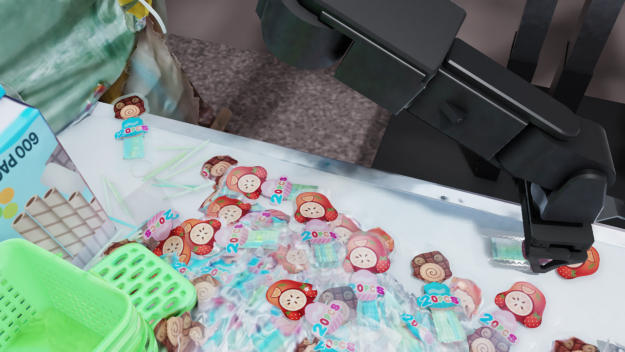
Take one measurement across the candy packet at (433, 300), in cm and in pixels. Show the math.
Physical size ≈ 5.6 cm
Endpoints: (417, 305), (459, 294)
Apparent size = √((459 − 417)² + (305 − 294)²) = 43 px
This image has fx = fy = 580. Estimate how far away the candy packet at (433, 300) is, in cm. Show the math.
Depth = focal length × physical size / apparent size = 580 × 5.6 / 43 = 75.5 cm
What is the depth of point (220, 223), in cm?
78.7
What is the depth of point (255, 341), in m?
0.643
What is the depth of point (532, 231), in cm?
64.8
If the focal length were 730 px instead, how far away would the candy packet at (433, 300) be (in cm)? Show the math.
Depth = focal length × physical size / apparent size = 730 × 5.6 / 43 = 95.1 cm
